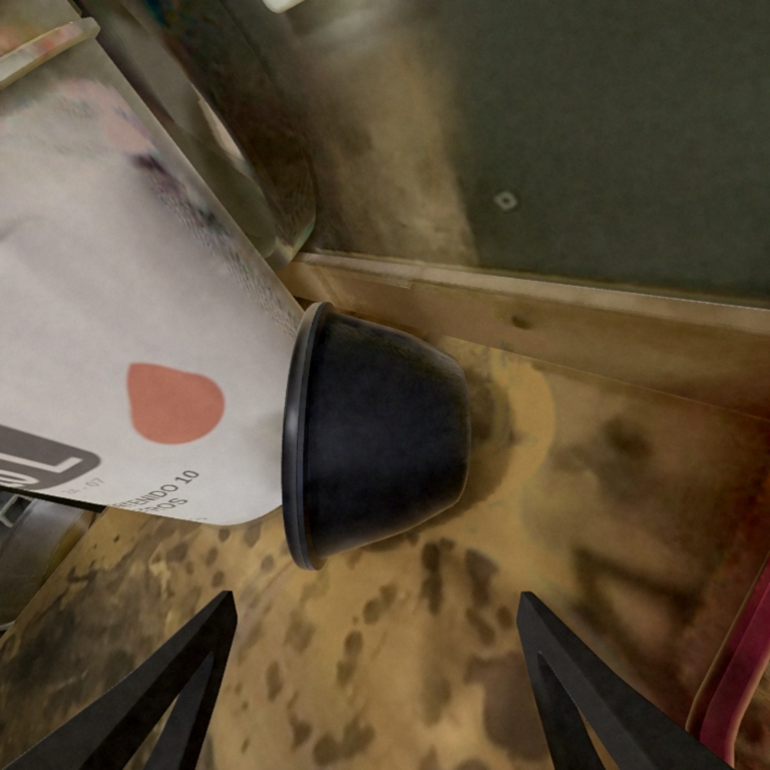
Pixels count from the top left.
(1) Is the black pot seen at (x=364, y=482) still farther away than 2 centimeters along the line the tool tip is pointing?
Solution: Yep
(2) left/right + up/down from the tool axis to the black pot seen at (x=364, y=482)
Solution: Just 0.6 centimeters left and 1.3 centimeters up.
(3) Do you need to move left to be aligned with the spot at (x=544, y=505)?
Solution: Nope
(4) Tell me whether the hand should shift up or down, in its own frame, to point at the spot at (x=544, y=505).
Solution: To aim directly at the spot at (x=544, y=505), the end effector must shift, in its own frame, down.
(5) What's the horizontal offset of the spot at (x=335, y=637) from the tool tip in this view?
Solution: 2.8 centimeters left to line up with the spot at (x=335, y=637).
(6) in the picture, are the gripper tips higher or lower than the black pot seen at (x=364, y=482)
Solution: The gripper tips are lower in the picture.
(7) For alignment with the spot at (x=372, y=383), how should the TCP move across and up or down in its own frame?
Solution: In the gripper's frame, pointing the fingers straight at the spot at (x=372, y=383) calls for a shift of 0.3 centimeters left and 5.1 centimeters up.
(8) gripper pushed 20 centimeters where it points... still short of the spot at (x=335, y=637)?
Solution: Nope
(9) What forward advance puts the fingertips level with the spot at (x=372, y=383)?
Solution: About 6.5 centimeters along the axis.
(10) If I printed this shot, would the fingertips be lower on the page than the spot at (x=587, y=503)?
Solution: Yep.
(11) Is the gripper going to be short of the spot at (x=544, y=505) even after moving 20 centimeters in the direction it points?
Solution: Nope
